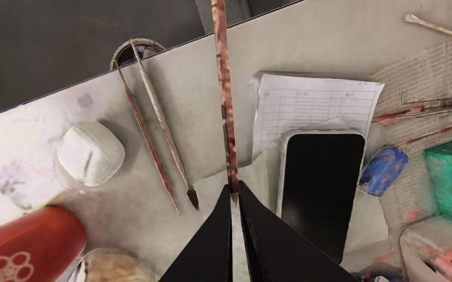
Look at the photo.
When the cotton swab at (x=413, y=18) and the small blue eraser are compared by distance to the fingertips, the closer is the small blue eraser.
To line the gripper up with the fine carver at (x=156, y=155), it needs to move 70 mm to the left.
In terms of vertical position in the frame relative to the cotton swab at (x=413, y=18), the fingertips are further down.
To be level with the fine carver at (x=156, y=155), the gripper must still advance 50 mm.
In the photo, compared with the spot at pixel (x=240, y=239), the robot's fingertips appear higher.
